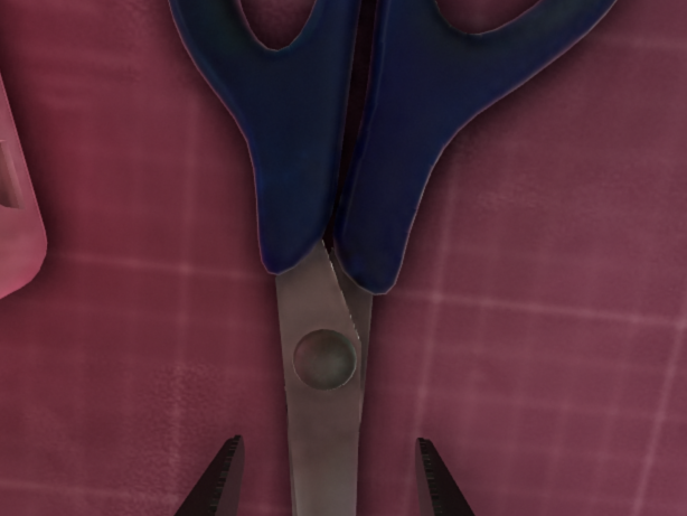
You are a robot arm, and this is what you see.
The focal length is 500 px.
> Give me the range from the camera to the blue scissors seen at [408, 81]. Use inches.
The blue scissors seen at [408, 81] lies at roughly 3.2 in from the camera.
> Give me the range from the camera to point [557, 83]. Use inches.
Point [557, 83] lies at roughly 3.7 in from the camera.
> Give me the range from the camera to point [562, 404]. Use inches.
Point [562, 404] lies at roughly 4.0 in from the camera.
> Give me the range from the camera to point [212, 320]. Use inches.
Point [212, 320] lies at roughly 3.9 in from the camera.
